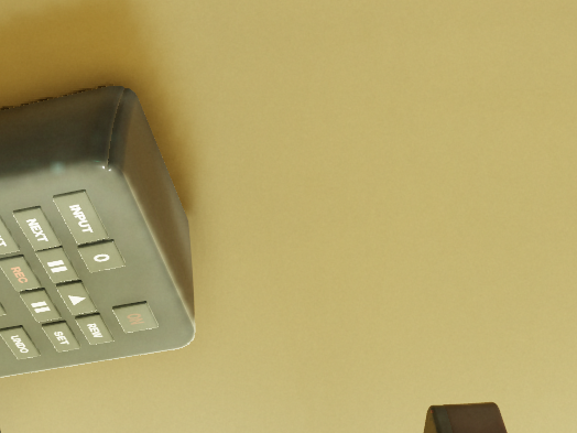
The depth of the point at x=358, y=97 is 18 centimetres.
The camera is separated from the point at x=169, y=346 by 19 centimetres.
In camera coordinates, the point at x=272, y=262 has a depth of 22 centimetres.
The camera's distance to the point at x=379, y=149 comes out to 19 centimetres.
